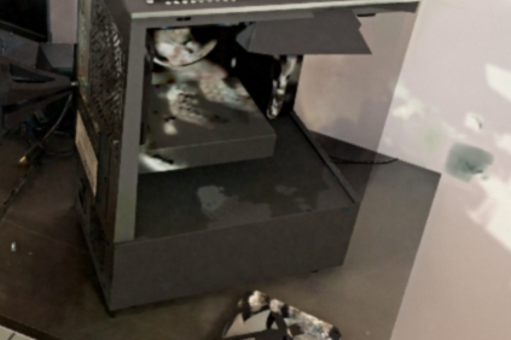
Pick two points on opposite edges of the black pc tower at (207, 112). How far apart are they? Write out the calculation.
True size ≈ 35.4 cm
Edges: (73, 114), (388, 111)
Size in pixels = sqrt((388 - 73)^2 + (114 - 111)^2) = 315 px
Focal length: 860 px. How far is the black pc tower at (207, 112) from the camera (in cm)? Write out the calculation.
Distance from the camera = focal length * true size / size in pixels = 860 * 35.4 / 315 = 96.6 cm
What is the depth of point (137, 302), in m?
0.954
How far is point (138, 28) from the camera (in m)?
0.752
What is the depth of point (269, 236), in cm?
98.1
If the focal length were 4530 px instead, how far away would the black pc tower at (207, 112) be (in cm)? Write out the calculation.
Distance from the camera = focal length * true size / size in pixels = 4530 * 35.4 / 315 = 509.1 cm
